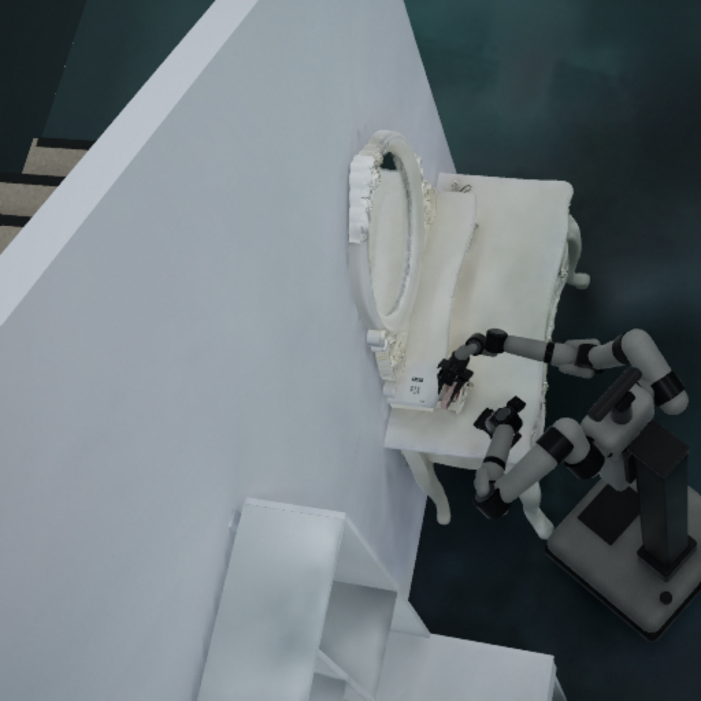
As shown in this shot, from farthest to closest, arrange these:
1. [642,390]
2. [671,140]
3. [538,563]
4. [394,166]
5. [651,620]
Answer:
[671,140] > [538,563] > [651,620] > [394,166] > [642,390]

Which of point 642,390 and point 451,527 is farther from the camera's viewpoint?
point 451,527

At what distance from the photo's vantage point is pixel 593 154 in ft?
18.033

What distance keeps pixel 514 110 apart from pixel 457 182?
110.1cm

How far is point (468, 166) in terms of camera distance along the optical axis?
5.599m

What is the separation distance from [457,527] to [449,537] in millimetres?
46

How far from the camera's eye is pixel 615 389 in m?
3.590

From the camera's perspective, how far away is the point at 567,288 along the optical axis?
17.342ft

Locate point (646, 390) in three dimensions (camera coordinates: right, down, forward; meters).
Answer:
(0.800, 0.109, 3.746)

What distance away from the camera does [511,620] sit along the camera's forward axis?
482.1 cm

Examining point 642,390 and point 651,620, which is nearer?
point 642,390

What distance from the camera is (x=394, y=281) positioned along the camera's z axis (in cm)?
426.0

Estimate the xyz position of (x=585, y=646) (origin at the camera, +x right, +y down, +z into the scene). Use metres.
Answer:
(0.800, 1.010, 4.730)

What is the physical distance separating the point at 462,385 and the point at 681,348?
1296 millimetres

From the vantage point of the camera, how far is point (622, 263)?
5.277 metres

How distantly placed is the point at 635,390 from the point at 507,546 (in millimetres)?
1356

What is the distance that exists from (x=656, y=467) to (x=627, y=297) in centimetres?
164.3

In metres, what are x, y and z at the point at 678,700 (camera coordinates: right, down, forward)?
(1.085, 1.157, 4.593)

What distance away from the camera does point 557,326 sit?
5231mm

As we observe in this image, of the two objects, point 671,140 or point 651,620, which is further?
point 671,140

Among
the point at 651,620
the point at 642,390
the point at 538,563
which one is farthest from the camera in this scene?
the point at 538,563

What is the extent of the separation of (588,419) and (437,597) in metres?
1.409

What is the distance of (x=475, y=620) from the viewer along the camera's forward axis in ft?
15.905
